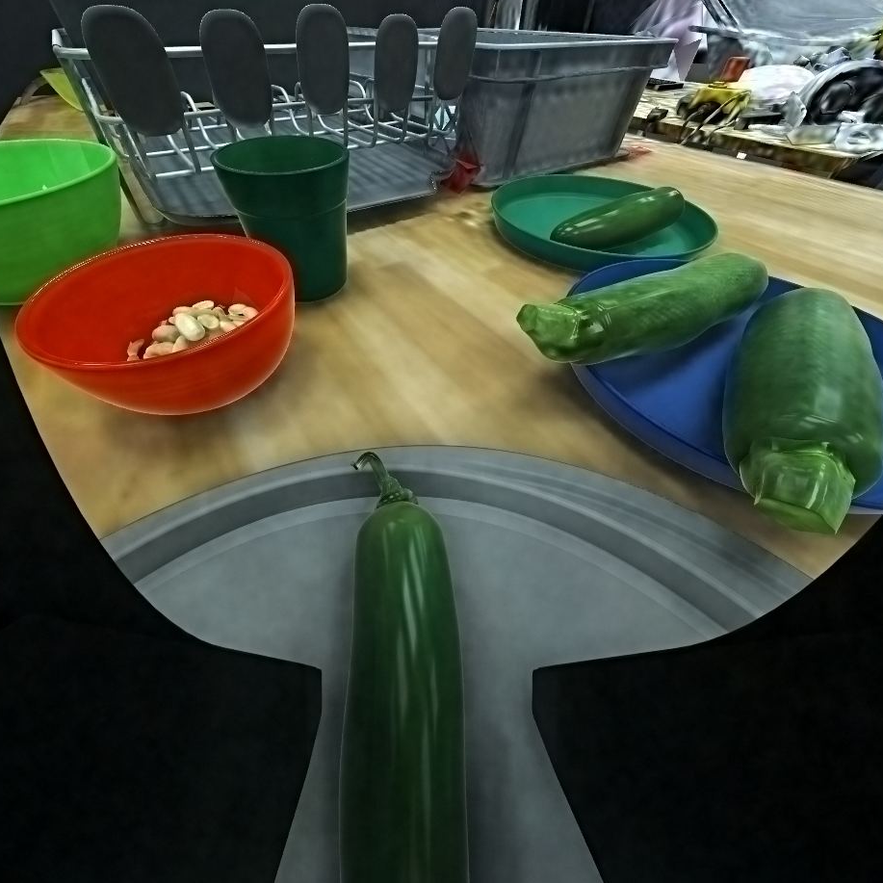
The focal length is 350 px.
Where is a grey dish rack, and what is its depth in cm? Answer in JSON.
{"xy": [398, 77], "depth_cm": 28.5}
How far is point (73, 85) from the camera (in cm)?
24.4
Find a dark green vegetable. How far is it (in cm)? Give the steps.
Pixel: (393, 607)
Opposite edges: (349, 668), (462, 668)
Span in the image = 462 - 349 = 113 px
True span ~ 3.0 cm
Distance = focal length * true span / span in the image = 350 * 3.0 / 113 = 9.3 cm
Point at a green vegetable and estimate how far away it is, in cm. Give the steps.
Pixel: (663, 201)
Opposite edges: (610, 202), (626, 245)
Span in the image = sqrt((626 - 610)**2 + (245 - 202)**2) = 46 px
True span ~ 3.7 cm
Distance = focal length * true span / span in the image = 350 * 3.7 / 46 = 28.2 cm
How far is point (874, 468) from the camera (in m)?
0.101
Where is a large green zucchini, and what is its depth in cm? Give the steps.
Pixel: (656, 305)
Opposite edges: (636, 277), (656, 352)
Span in the image = sqrt((656 - 636)**2 + (352 - 277)**2) = 78 px
True span ~ 3.8 cm
Distance = focal length * true span / span in the image = 350 * 3.8 / 78 = 17.1 cm
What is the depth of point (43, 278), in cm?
22.6
